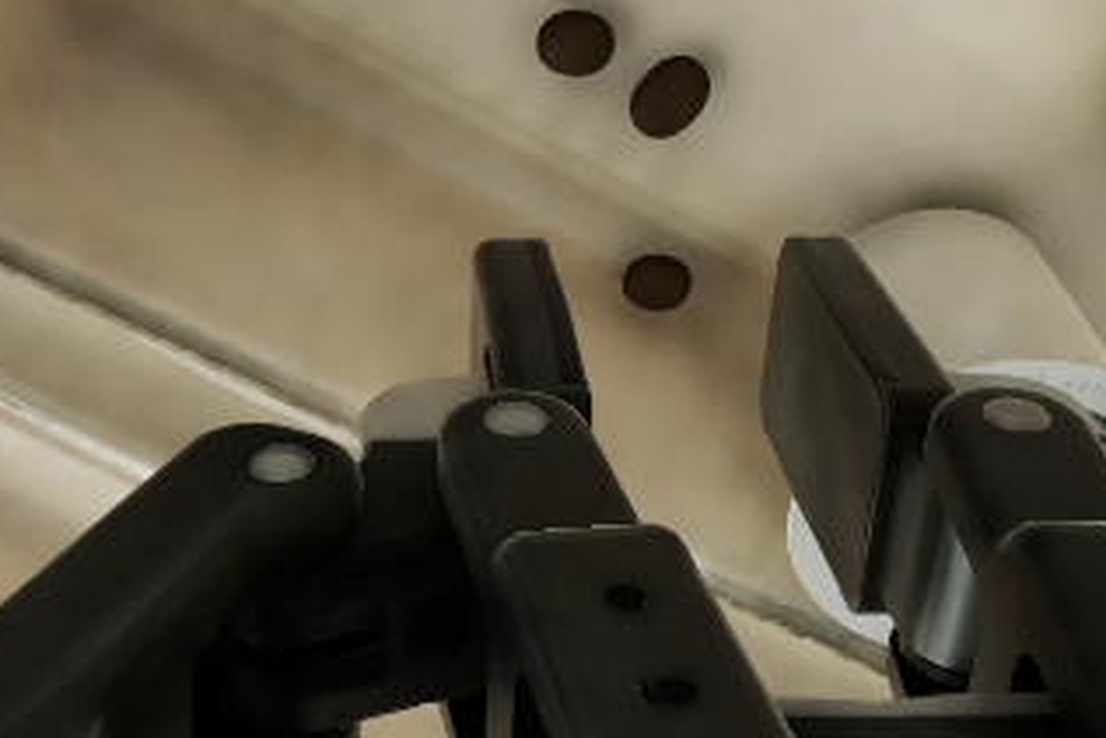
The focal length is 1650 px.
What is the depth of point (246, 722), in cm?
12.6
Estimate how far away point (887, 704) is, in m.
0.101
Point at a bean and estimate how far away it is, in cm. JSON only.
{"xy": [687, 82], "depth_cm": 22.2}
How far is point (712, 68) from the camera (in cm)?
22.5
